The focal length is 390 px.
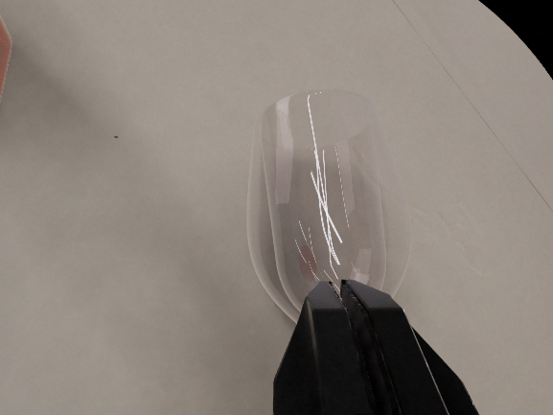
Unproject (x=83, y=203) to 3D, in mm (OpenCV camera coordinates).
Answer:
(-87, -2, 176)

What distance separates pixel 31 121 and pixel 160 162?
6.0cm

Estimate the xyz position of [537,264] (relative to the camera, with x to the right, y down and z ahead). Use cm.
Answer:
(16.2, 3.5, 24.0)

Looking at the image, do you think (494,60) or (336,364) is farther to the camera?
(494,60)

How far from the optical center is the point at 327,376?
6.5 centimetres

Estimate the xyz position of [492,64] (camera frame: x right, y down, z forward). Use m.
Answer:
(0.156, -0.103, 0.282)

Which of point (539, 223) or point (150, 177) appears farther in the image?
point (539, 223)

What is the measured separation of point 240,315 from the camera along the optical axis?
0.18 m

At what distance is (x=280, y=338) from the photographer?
0.18 metres

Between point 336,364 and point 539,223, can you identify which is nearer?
point 336,364

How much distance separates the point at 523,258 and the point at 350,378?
8.79 inches

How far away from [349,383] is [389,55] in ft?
0.79

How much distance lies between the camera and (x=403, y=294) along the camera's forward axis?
20.8cm

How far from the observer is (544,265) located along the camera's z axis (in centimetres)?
24.2

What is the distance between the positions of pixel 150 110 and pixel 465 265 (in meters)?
0.19

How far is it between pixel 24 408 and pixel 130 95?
0.474 ft

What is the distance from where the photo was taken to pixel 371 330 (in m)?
0.08

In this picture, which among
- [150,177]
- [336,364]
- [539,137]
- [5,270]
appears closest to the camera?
[336,364]

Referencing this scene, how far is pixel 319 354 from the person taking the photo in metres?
0.07

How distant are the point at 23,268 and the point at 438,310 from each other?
0.20 meters

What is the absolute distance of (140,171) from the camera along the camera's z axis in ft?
0.61

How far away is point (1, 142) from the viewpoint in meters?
0.17

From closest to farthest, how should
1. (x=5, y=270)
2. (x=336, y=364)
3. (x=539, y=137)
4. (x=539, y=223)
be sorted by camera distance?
(x=336, y=364)
(x=5, y=270)
(x=539, y=223)
(x=539, y=137)
